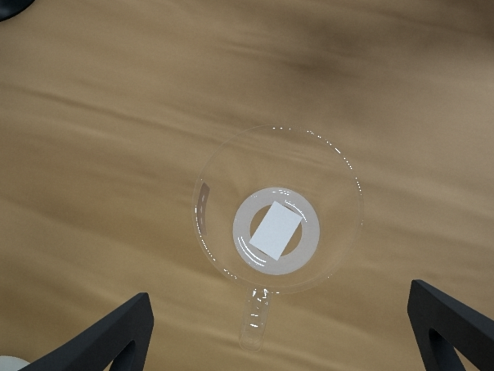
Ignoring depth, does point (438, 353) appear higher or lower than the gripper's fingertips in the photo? Lower.
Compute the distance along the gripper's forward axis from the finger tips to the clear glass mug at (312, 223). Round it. 11 cm.
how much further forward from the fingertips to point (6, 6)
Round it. 24 cm.
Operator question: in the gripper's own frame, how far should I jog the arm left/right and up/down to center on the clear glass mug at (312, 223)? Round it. 3 cm to the right; 4 cm down.
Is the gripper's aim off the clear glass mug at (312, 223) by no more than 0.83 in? Nope.
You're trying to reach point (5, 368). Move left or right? Left.
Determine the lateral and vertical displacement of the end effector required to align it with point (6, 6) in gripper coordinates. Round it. 25 cm to the left; 11 cm up.
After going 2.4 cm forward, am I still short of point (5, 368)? Yep.
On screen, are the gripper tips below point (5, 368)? Nope.
